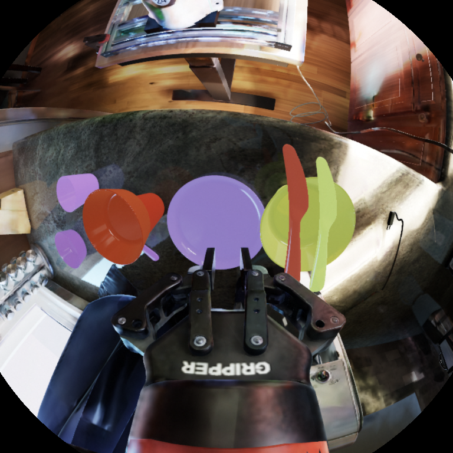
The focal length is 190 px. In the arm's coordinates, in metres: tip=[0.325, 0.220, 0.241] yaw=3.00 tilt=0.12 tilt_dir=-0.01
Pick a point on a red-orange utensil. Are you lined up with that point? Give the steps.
Red-orange utensil: at (300, 183)
Going straight down, the gripper lands at: (238, 204)
Gap right in the image ≈ 0.071 m
Gap up in the image ≈ 0.065 m
Image right, in the arm's axes = (cos(yaw), sin(yaw)) = (cos(3.00), sin(3.00)) = (-0.990, 0.141)
Image up, in the arm's axes = (-sin(yaw), cos(yaw)) = (-0.141, -0.990)
Move = gap right * image right + gap up * image up = 0.071 * (-0.990, 0.141) + 0.065 * (-0.141, -0.990) = (-0.079, -0.054) m
Target = tip + move = (0.325, 0.220) + (-0.079, -0.054) = (0.246, 0.166) m
Distance to move = sqrt((-0.079)^2 + (-0.054)^2) = 0.096 m
Lined up (within 0.02 m)? 0.096 >= 0.02, so no
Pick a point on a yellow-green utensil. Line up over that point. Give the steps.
Yellow-green utensil: at (327, 201)
Going straight down, the gripper lands at: (238, 204)
Gap right in the image ≈ 0.104 m
Gap up in the image ≈ 0.048 m
Image right, in the arm's axes = (cos(yaw), sin(yaw)) = (cos(3.00), sin(3.00)) = (-0.990, 0.141)
Image up, in the arm's axes = (-sin(yaw), cos(yaw)) = (-0.141, -0.990)
Move = gap right * image right + gap up * image up = 0.104 * (-0.990, 0.141) + 0.048 * (-0.141, -0.990) = (-0.110, -0.033) m
Target = tip + move = (0.325, 0.220) + (-0.110, -0.033) = (0.215, 0.187) m
Distance to move = sqrt((-0.110)^2 + (-0.033)^2) = 0.115 m
Already lined up (within 0.02 m)? 0.115 >= 0.02, so no
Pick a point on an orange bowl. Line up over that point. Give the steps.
Orange bowl: at (120, 241)
Going straight down, the gripper lands at: (238, 204)
Gap right in the image ≈ -0.197 m
Gap up in the image ≈ -0.042 m
Image right, in the arm's axes = (cos(yaw), sin(yaw)) = (cos(3.00), sin(3.00)) = (-0.990, 0.141)
Image up, in the arm's axes = (-sin(yaw), cos(yaw)) = (-0.141, -0.990)
Move = gap right * image right + gap up * image up = -0.197 * (-0.990, 0.141) + (-0.042) * (-0.141, -0.990) = (0.201, 0.014) m
Target = tip + move = (0.325, 0.220) + (0.201, 0.014) = (0.526, 0.234) m
Distance to move = sqrt(0.201^2 + 0.014^2) = 0.201 m
Already lined up (within 0.02 m)? 0.201 >= 0.02, so no
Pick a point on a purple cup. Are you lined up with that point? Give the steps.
Purple cup: at (66, 191)
Going straight down, the gripper lands at: (238, 204)
Gap right in the image ≈ -0.374 m
Gap up in the image ≈ 0.049 m
Image right, in the arm's axes = (cos(yaw), sin(yaw)) = (cos(3.00), sin(3.00)) = (-0.990, 0.141)
Image up, in the arm's axes = (-sin(yaw), cos(yaw)) = (-0.141, -0.990)
Move = gap right * image right + gap up * image up = -0.374 * (-0.990, 0.141) + 0.049 * (-0.141, -0.990) = (0.363, -0.101) m
Target = tip + move = (0.325, 0.220) + (0.363, -0.101) = (0.688, 0.119) m
Distance to move = sqrt(0.363^2 + (-0.101)^2) = 0.377 m
Lined up (within 0.02 m)? 0.377 >= 0.02, so no
